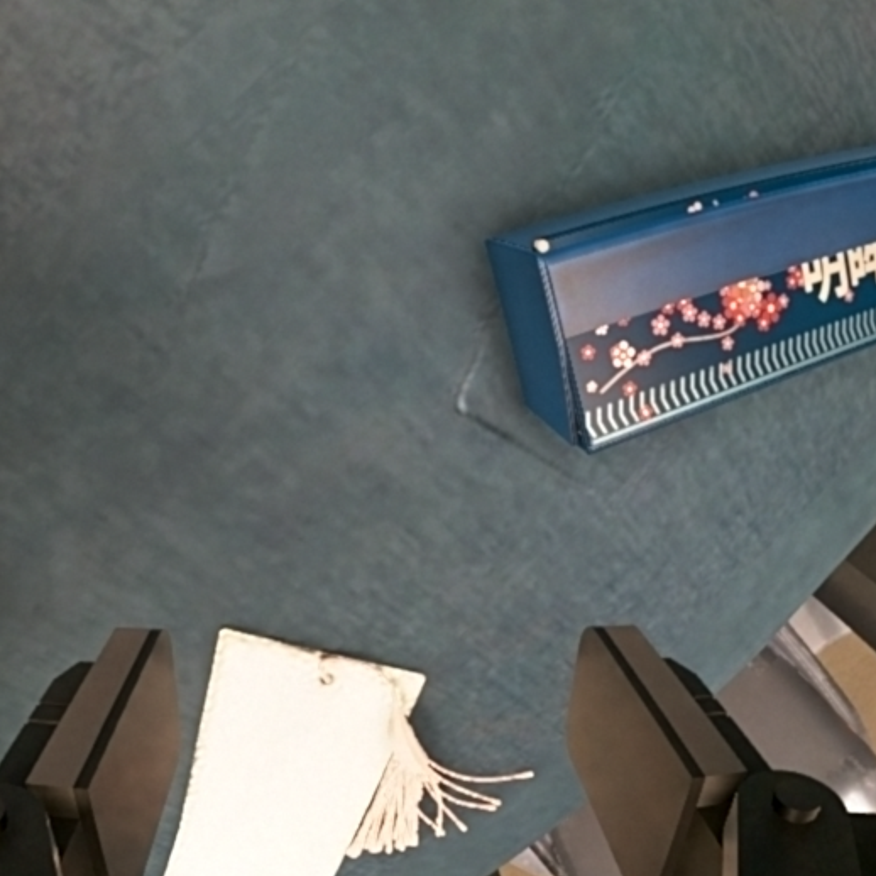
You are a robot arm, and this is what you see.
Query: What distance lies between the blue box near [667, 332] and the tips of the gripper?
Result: ~12.1cm
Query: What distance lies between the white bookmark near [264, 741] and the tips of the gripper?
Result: ~15.8cm
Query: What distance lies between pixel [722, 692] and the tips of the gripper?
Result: ~41.7cm
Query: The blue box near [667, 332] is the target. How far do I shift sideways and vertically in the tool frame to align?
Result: right 7.5cm; up 4.6cm
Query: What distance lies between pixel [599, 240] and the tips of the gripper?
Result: ~11.7cm
